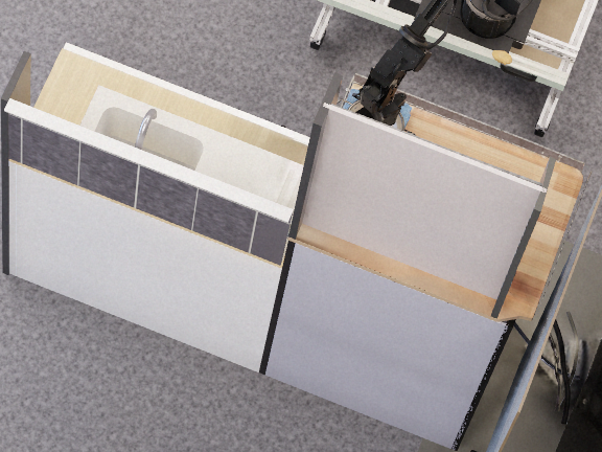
[request] Depth estimate for the white cabinet at (177,90), please. Report lengths in feet.
[reply] 15.2 feet
[request] I want to know how far the point at (377,129) is from the camera. Report lengths in feet.
[reply] 13.3 feet
[request] Tell me how far into the scene the point at (55,337) sits, measured from the camera. Report lengths in feet.
[reply] 16.2 feet
[request] Of the point at (438,168) and the point at (267,423), which is a longer way from the camera?
[reply] the point at (267,423)
[request] please estimate depth for the point at (92,365)
Report lengths in feet.
[reply] 16.2 feet
[request] How far away does the point at (381,353) sit from the point where this was shot? Report lengths in feet.
[reply] 15.3 feet
